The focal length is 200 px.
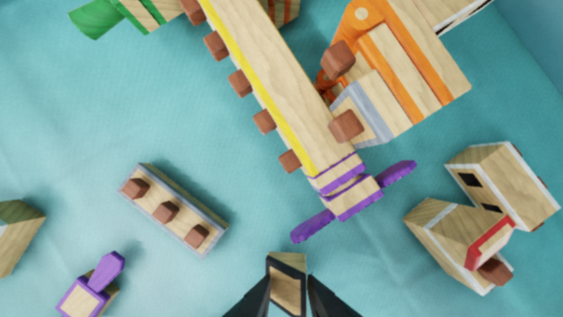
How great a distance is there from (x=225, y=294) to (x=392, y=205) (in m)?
0.17

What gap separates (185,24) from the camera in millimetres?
187

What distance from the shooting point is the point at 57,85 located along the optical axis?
0.598ft

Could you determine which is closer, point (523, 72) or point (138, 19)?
point (138, 19)

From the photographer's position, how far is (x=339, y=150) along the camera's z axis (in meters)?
0.12

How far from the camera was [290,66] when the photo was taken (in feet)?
0.40

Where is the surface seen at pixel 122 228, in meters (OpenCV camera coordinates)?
(-0.147, 0.064, 0.178)

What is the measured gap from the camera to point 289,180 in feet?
0.60

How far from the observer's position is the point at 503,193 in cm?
15.4

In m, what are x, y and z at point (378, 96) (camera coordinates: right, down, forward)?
(0.043, -0.028, 0.089)

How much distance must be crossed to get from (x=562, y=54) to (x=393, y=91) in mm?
222

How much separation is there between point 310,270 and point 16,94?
0.32 meters

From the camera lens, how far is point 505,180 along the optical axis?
15.4 centimetres

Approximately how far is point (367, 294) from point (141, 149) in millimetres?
246

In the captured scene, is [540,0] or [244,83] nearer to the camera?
[244,83]

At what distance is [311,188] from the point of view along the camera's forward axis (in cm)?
18.3

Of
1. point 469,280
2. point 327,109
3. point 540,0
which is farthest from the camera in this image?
point 540,0
